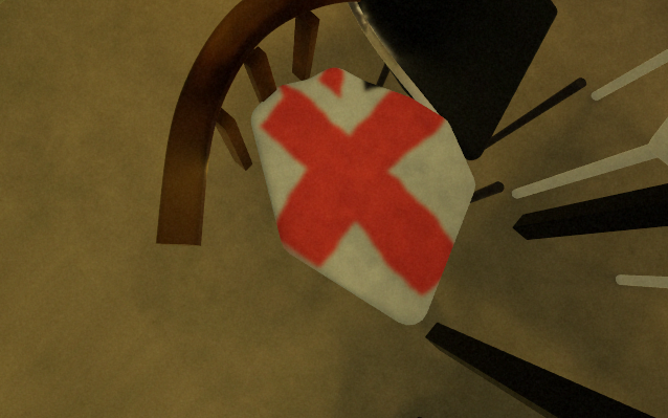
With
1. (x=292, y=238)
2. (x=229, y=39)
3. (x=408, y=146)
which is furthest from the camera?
(x=408, y=146)

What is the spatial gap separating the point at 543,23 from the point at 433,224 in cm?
42.2

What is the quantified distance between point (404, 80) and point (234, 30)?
291 millimetres

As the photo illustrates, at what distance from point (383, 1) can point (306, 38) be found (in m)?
0.231

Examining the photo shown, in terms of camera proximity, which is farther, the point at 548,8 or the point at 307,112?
the point at 548,8

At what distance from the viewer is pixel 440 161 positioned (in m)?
0.476

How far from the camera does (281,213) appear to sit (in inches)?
17.59

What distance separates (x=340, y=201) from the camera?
455 millimetres

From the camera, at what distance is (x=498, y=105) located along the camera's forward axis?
22.95 inches

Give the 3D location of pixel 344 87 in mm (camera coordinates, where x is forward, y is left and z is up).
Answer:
(479, -13, 164)

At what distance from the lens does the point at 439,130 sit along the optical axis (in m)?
0.482

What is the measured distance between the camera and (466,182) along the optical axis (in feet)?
1.558

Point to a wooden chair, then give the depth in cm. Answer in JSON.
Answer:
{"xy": [276, 0], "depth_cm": 38.8}

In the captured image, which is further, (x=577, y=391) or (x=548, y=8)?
(x=548, y=8)

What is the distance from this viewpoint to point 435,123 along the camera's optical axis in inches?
19.03

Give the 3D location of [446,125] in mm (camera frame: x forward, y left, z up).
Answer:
(486, -148, 112)

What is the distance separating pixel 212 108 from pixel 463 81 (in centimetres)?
41.1

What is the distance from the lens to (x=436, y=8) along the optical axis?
601mm
